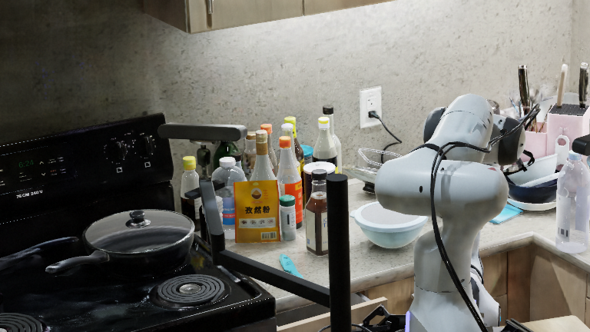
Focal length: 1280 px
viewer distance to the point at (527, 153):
2.8 m
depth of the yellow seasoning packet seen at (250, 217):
3.3 m
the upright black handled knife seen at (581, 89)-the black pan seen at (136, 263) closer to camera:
the black pan
